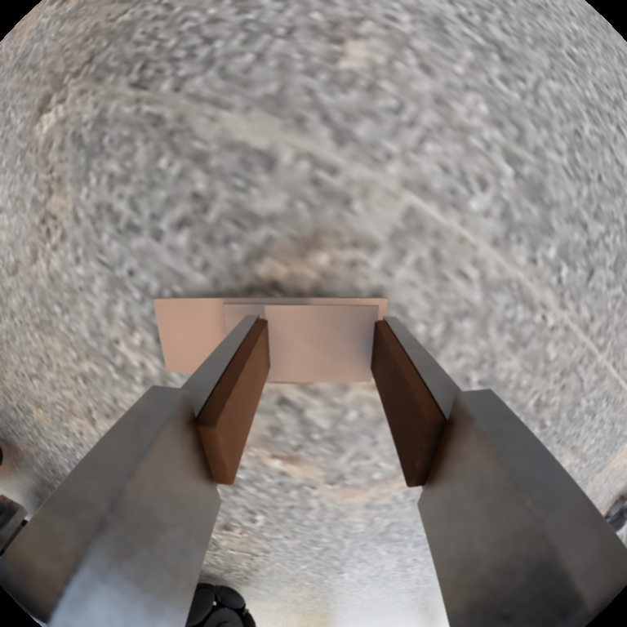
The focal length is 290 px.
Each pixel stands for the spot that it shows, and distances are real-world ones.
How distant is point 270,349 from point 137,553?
66 millimetres

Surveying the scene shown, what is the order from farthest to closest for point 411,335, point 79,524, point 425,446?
point 411,335, point 425,446, point 79,524

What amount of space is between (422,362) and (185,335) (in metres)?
0.083

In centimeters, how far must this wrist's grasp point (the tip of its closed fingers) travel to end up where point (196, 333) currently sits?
4.8

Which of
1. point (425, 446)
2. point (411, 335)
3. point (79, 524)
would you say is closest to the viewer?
point (79, 524)

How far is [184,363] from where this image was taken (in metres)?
0.103

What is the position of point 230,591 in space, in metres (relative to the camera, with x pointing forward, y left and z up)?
(0.171, 0.078, -0.263)

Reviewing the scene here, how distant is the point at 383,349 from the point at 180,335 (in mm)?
74

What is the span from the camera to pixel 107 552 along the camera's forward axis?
1.3cm

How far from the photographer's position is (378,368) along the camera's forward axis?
72 millimetres

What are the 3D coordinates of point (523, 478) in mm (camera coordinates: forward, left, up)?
(19, -20, -16)

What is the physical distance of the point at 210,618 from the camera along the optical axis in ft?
0.425

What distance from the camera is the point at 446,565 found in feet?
0.084

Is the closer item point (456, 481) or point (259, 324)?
point (456, 481)

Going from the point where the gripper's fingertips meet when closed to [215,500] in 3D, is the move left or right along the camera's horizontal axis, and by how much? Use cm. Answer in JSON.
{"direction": "left", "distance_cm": 1.9}

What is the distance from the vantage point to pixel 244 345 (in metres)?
0.062

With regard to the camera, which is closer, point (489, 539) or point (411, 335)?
point (489, 539)

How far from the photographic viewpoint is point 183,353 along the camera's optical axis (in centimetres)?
10.1

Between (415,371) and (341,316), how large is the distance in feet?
0.102

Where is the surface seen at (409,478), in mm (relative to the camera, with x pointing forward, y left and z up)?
(40, -16, -28)

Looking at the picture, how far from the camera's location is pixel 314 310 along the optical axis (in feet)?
0.254

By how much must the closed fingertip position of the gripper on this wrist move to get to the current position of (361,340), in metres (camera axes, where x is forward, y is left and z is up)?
(-0.002, -0.011, 0.001)

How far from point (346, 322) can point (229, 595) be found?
289mm

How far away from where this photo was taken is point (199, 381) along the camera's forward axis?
0.046m

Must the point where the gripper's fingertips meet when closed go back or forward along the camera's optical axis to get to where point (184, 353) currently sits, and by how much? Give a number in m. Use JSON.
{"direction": "forward", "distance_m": 0.019}

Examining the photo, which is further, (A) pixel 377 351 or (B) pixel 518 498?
(A) pixel 377 351
